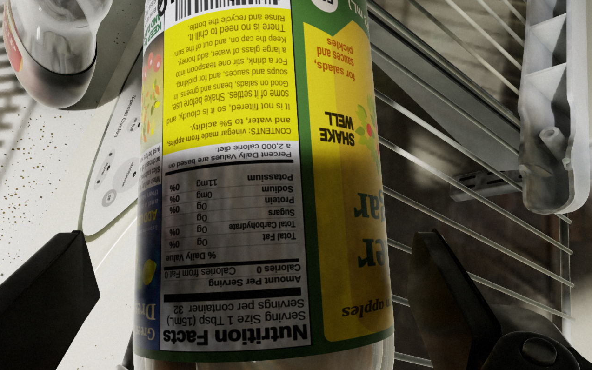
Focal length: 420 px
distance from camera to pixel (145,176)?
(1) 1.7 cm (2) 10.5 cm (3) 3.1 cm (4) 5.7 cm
2
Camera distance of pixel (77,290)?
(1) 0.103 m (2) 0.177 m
1
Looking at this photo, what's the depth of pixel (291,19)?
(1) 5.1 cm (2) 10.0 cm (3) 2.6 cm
2
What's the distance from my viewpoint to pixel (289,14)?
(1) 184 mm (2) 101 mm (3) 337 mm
2
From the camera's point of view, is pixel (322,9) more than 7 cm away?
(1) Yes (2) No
1
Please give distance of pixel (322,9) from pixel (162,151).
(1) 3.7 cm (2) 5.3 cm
2
